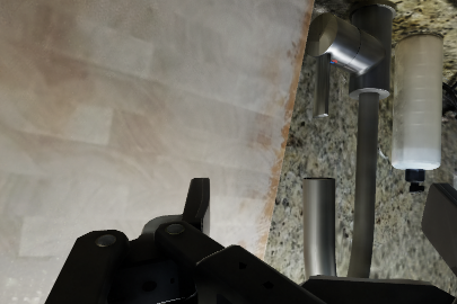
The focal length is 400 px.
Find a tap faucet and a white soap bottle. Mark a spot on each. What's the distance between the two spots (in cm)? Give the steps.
Tap faucet: pixel (374, 66), depth ≈ 44.8 cm
White soap bottle: pixel (415, 105), depth ≈ 51.3 cm
Difference in the image plane ≈ 8.1 cm
Depth difference = 51.3 − 44.8 = 6.5 cm
Total distance = √(difference in the image plane² + depth difference²) = √(8.1² + 6.5²) = 10.4 cm
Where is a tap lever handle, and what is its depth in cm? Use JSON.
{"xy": [333, 35], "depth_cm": 40.2}
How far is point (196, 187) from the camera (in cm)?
14.5
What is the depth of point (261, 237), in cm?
37.5
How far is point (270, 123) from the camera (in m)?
0.358
